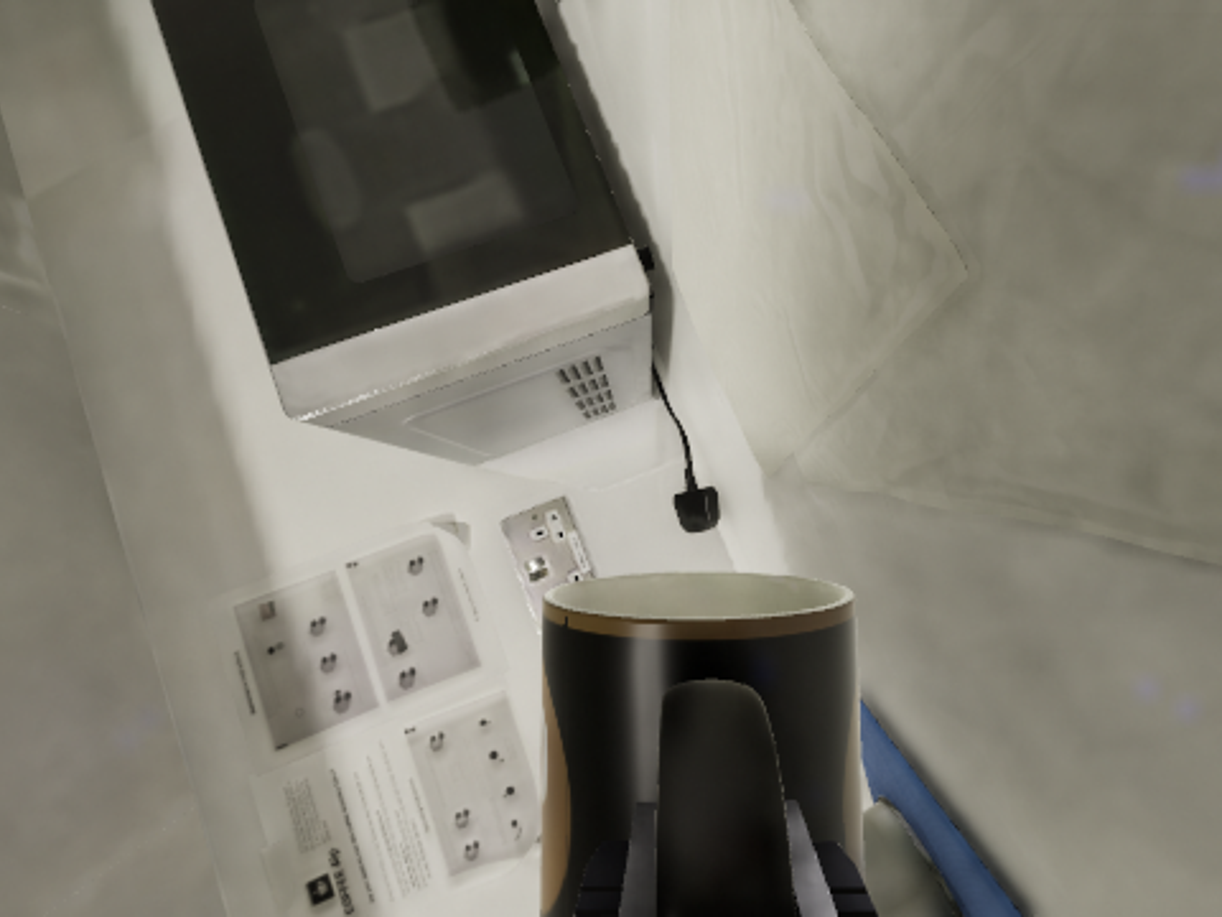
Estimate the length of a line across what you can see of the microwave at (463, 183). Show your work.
Actual span: about 23.4 cm
Edges: (234, 259), (590, 142)
Span in pixels = sqrt((590 - 234)^2 + (259 - 142)^2) = 375 px
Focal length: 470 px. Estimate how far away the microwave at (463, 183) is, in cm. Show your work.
Distance from the camera = focal length * actual span / span in pixels = 470 * 23.4 / 375 = 29.3 cm
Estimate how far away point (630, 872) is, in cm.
6.8
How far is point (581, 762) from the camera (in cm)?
10.5
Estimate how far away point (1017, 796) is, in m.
0.15
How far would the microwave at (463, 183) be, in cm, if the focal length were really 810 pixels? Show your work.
Distance from the camera = focal length * actual span / span in pixels = 810 * 23.4 / 375 = 50.5 cm
